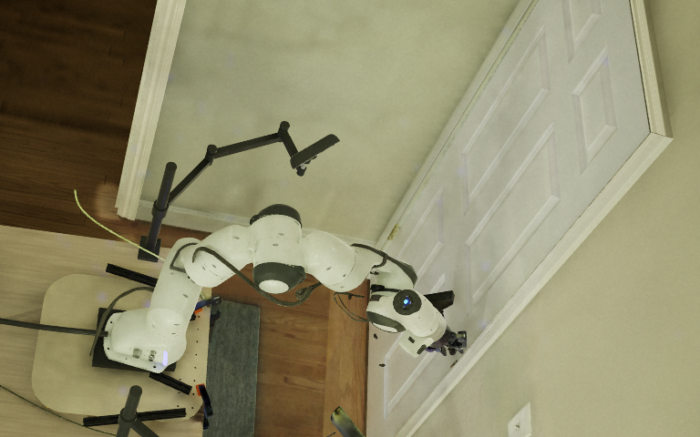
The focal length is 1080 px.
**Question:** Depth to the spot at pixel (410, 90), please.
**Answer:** about 351 centimeters

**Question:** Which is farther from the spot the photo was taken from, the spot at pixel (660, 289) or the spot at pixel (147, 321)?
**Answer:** the spot at pixel (147, 321)

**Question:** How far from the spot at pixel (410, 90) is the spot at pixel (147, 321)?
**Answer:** about 119 centimeters

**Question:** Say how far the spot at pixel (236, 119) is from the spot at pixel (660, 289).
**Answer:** about 192 centimeters

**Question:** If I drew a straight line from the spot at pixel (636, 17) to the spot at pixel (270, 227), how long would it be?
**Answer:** about 95 centimeters

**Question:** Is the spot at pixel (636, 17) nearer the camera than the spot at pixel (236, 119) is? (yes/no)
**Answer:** yes

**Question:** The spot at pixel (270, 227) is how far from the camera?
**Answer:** about 252 centimeters

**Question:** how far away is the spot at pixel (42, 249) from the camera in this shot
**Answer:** about 309 centimeters

